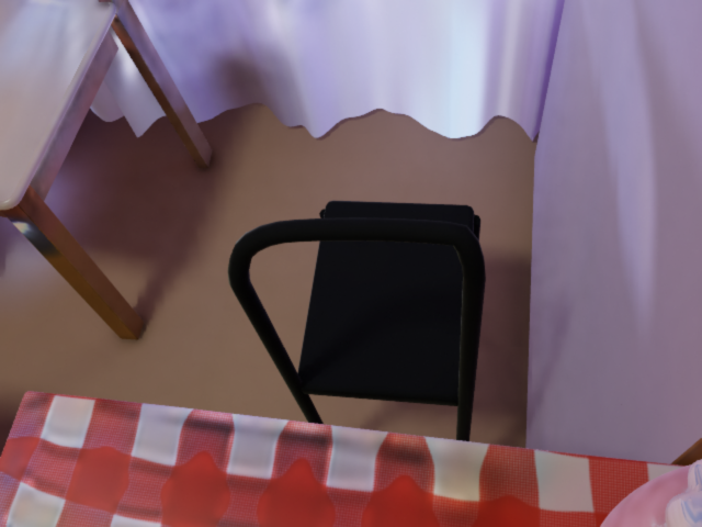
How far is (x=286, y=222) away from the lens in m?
0.536

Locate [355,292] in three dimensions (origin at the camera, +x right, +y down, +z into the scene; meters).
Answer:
(0.006, 0.036, 0.866)

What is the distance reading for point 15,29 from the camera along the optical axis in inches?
39.86

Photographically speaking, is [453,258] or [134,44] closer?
[453,258]

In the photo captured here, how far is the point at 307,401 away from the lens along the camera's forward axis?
2.806ft

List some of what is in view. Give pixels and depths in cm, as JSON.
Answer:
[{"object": "black seat", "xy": [383, 301], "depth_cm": 85.6}, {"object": "white chair", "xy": [36, 119], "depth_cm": 91.9}]

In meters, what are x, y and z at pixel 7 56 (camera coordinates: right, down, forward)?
(-0.481, -0.289, 0.986)

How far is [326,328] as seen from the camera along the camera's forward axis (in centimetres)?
84.7

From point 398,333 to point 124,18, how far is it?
638 mm

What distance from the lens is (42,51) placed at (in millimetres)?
983

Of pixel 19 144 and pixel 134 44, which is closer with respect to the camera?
pixel 19 144

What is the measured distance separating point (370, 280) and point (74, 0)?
609 millimetres

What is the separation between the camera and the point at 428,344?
32.34 inches

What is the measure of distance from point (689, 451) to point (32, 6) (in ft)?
3.441

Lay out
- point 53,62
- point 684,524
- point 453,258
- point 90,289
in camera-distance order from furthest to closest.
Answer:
1. point 90,289
2. point 53,62
3. point 453,258
4. point 684,524

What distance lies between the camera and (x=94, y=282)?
1.089 m

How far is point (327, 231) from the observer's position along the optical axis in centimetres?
52.2

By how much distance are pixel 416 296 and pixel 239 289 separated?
12.32 inches
